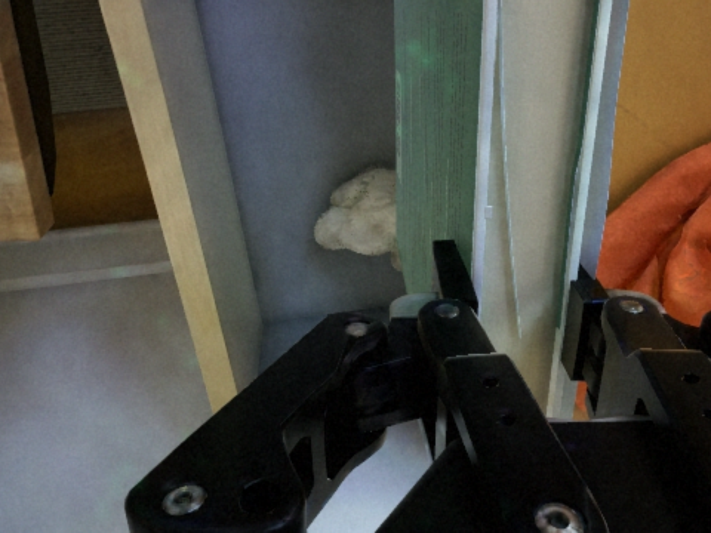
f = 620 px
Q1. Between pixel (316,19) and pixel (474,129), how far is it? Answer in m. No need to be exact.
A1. 0.48 metres

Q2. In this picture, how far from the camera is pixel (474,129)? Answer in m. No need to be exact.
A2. 0.13 metres

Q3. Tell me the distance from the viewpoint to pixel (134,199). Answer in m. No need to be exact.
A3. 1.20 metres

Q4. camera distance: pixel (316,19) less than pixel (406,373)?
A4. no

